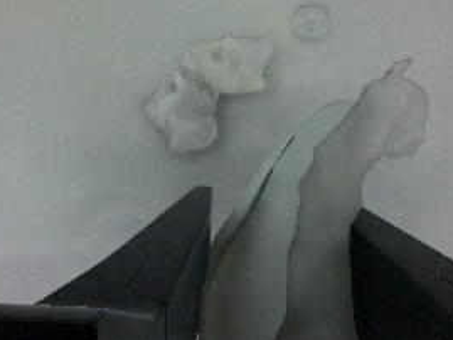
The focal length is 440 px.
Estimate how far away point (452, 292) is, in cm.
6.0
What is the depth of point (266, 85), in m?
0.326
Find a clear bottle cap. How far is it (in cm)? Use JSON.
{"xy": [310, 17], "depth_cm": 34.6}
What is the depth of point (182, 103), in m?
0.328
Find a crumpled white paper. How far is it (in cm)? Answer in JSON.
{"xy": [191, 110], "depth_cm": 32.9}
